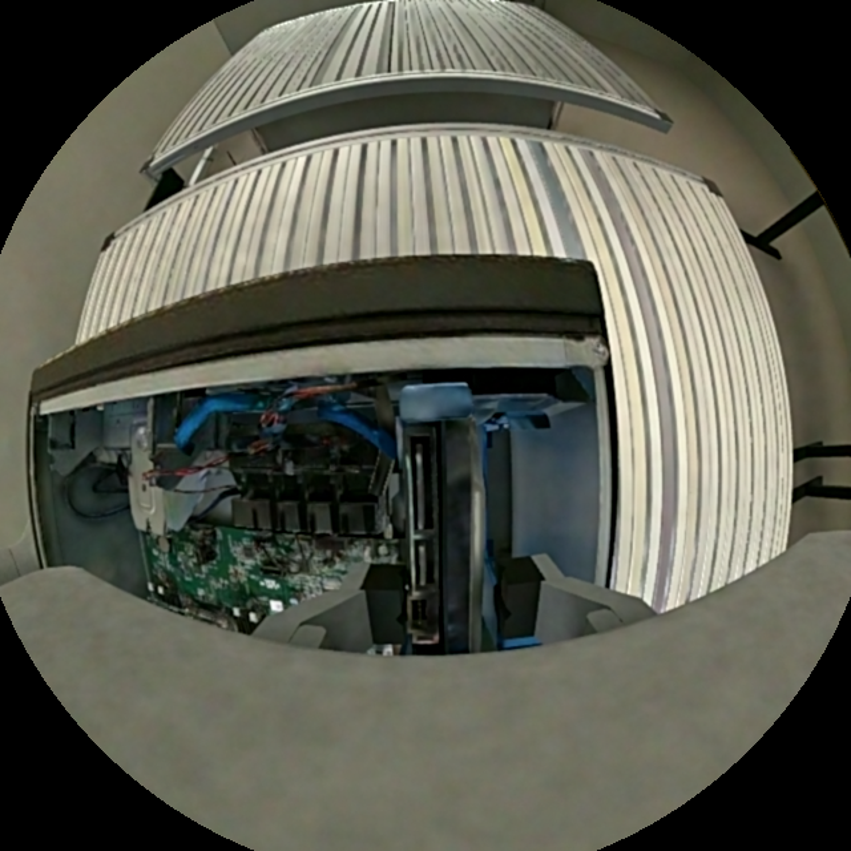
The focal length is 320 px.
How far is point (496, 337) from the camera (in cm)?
10.2
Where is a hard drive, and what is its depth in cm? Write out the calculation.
Location: (439, 422)
Endpoints: (405, 519), (485, 518)
Size in the image = √((485 - 405)² + (519 - 518)²) = 80 px
True size ≈ 2.1 cm
Distance from the camera = focal length · true size / size in the image = 320 · 2.1 / 80 = 8.4 cm
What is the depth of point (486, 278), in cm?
9.9
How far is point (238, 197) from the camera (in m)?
0.30
